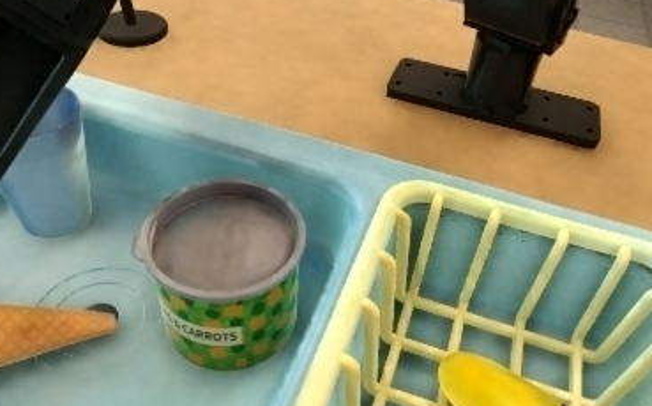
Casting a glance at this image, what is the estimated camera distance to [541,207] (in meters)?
0.259

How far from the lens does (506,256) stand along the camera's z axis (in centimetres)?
25.6

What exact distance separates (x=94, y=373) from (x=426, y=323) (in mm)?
153

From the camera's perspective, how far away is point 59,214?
0.925 feet

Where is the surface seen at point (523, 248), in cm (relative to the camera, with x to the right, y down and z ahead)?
(9.0, 2.0, 24.9)

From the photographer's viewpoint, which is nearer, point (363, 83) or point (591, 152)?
point (591, 152)

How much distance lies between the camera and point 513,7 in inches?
16.63

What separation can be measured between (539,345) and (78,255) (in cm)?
23.3

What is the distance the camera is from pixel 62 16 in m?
0.126

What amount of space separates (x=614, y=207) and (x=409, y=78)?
0.220 m

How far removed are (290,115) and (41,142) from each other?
272 mm

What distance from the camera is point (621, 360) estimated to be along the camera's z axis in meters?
0.244

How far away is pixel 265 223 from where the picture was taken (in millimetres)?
243

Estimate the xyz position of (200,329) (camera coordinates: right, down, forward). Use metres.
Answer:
(-0.050, 0.050, 0.223)

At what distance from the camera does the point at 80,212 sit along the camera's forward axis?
29.3 cm

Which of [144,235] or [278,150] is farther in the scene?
[278,150]
